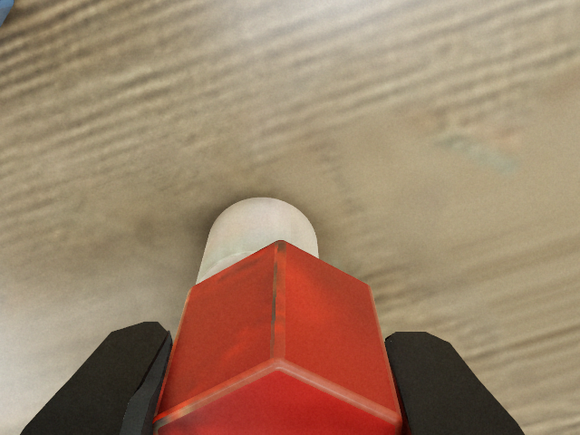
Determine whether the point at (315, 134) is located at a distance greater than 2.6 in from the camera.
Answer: yep
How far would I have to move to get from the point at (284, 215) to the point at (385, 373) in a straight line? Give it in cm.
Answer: about 5.4 cm
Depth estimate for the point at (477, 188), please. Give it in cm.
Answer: about 15.0 cm
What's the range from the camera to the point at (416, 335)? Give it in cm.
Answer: about 11.3 cm
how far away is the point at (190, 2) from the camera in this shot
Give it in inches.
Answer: about 5.2 in
